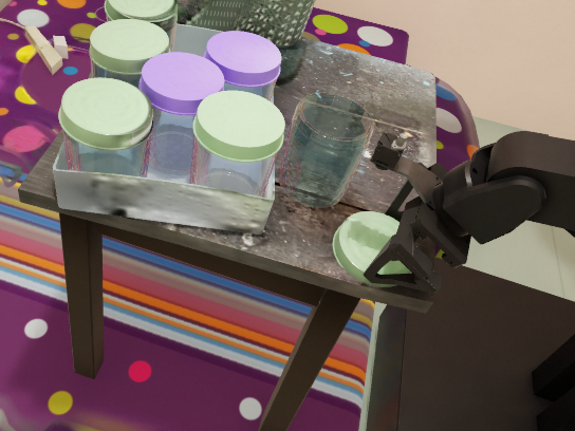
> Give your best guess for how wide the green lid @ (x=240, y=131) is.
Looks like 0.093 meters.
> Please estimate how far the green lid @ (x=240, y=131) lies from the grey tray @ (x=166, y=207).
That's roughly 0.123 meters.
> the purple lid @ (x=235, y=49) vs the green lid @ (x=240, y=131), which is further away
I'd go with the purple lid.
